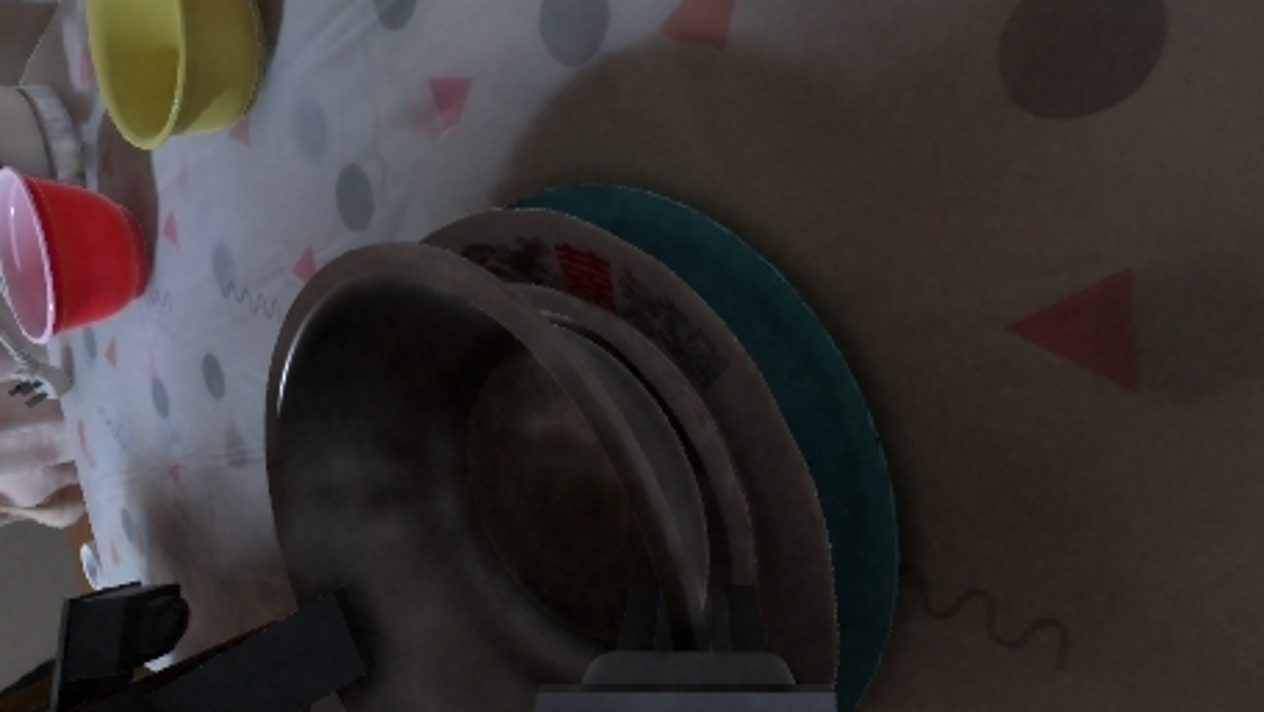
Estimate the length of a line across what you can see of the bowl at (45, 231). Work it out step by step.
Real size ≈ 9.5 cm
Edge pixels: (54, 182), (89, 324)
Size in the image = √((89 − 54)² + (324 − 182)²) = 146 px
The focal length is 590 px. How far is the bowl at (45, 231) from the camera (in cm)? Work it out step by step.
Depth = focal length × real size ÷ size in the image = 590 × 9.5 ÷ 146 = 38.4 cm
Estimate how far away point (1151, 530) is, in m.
0.14
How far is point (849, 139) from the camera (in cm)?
15.9
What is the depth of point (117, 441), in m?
0.52
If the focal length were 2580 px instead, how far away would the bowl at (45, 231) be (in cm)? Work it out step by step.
Depth = focal length × real size ÷ size in the image = 2580 × 9.5 ÷ 146 = 167.9 cm
